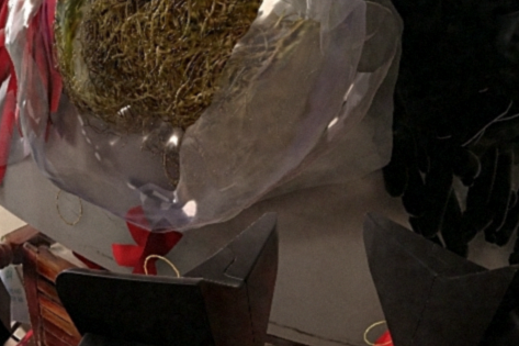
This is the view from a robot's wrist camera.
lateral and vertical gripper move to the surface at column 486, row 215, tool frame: Right: 129mm, down: 32mm.
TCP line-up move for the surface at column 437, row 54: Right: 65mm, up: 70mm.
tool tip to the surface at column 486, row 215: 148mm.
